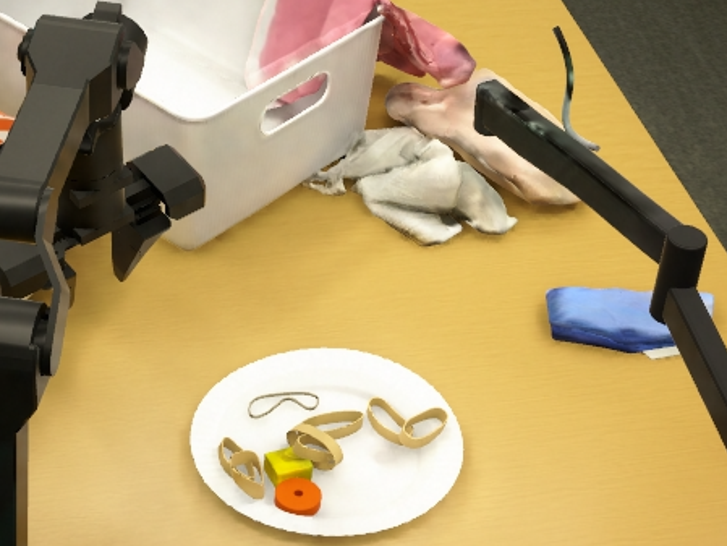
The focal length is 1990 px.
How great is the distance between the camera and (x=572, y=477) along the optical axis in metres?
1.67

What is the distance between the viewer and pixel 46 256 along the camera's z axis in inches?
49.46

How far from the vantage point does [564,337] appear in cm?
180.6

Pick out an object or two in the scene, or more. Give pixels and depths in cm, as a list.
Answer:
- yellow block (287, 467): 162.4 cm
- rubber band (402, 420): 169.2 cm

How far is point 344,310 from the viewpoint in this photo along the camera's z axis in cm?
182.0

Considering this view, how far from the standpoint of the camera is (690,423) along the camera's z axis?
1.74 m

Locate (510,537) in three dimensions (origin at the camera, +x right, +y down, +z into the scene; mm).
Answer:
(119, 213, 1612)

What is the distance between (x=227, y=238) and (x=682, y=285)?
73.1cm

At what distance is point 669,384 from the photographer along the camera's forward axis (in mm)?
1777

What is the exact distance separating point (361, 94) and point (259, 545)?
0.56m

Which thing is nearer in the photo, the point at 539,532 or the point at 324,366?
the point at 539,532

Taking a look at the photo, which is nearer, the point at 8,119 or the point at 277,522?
the point at 277,522

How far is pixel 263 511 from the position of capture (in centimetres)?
159.1

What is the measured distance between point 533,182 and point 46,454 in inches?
22.36

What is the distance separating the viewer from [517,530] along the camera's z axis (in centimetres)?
161.9

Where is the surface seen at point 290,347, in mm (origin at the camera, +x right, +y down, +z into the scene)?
(-65, 66, 1773)

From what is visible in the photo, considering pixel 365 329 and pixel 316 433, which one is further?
pixel 365 329

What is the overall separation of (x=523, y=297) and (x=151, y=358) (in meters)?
0.36
